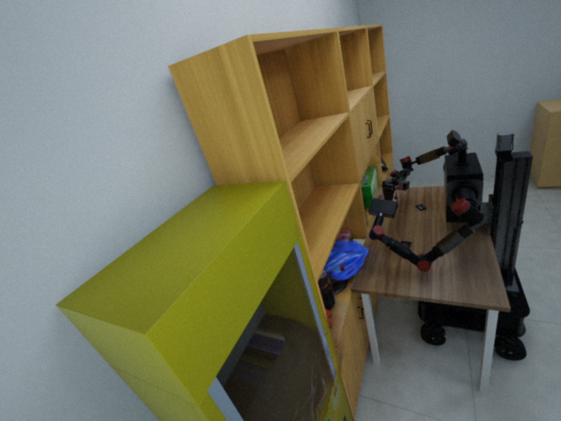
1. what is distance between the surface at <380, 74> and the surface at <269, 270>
around 8.5 feet
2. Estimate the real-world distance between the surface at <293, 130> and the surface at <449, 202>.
around 3.1 feet
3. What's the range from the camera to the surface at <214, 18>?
around 3.5 feet
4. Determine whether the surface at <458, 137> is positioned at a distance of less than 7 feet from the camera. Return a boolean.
true
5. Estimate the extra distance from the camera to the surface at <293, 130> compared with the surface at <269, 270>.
around 2.3 feet
